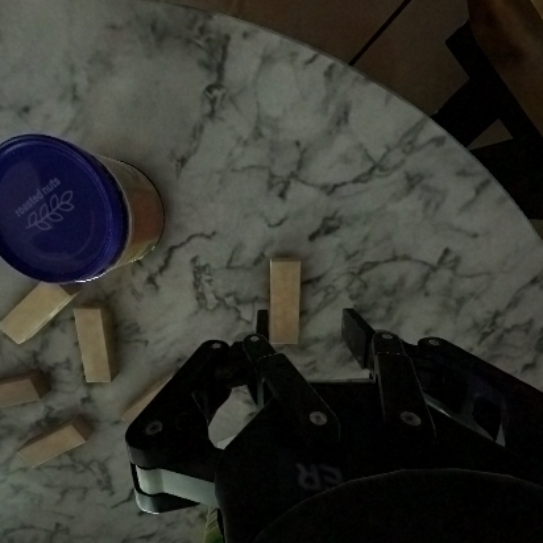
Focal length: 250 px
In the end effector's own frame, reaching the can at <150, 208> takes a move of 11 cm left, 7 cm up and 3 cm forward.
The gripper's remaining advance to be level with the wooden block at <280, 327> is 4 cm.
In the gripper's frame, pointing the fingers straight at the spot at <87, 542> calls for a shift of 25 cm left and 34 cm down.
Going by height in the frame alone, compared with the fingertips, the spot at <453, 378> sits lower.
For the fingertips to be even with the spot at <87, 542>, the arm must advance 6 cm.
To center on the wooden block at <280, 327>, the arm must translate left.
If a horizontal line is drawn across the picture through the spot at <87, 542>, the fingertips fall above it.
